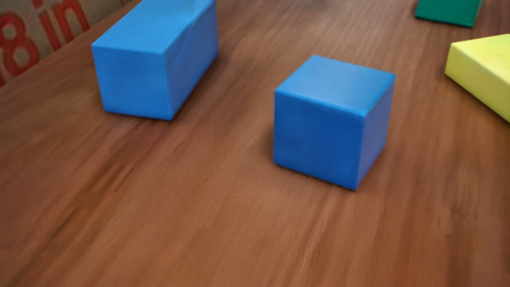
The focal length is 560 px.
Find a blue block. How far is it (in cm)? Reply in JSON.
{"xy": [137, 46], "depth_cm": 20.1}
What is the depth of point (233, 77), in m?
0.24
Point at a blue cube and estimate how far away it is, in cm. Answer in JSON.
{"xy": [354, 111], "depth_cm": 16.3}
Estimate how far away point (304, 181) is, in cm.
18.4
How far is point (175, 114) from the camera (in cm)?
21.9
